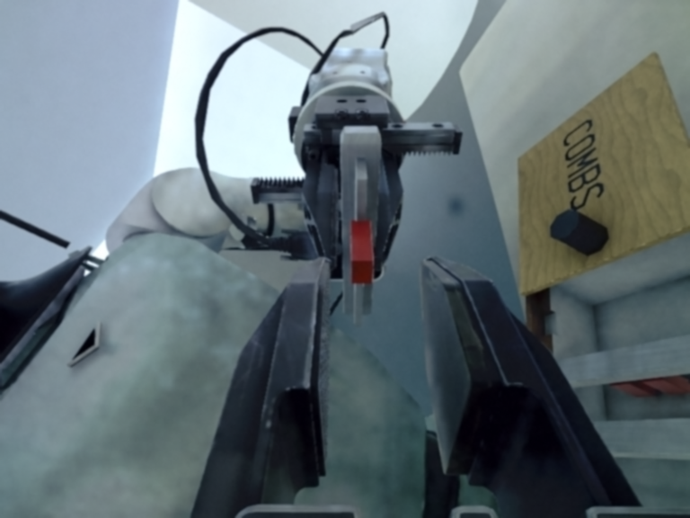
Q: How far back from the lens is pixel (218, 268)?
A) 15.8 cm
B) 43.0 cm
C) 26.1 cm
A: C) 26.1 cm
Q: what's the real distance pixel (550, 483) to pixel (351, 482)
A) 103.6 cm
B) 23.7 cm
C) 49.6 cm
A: B) 23.7 cm
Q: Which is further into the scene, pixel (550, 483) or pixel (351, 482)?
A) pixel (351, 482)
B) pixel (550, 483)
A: A) pixel (351, 482)
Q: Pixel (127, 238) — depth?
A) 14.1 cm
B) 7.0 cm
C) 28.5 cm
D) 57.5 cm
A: C) 28.5 cm
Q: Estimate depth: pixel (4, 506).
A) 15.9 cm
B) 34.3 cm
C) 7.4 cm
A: A) 15.9 cm
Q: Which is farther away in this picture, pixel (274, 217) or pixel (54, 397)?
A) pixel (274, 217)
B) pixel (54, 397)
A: A) pixel (274, 217)
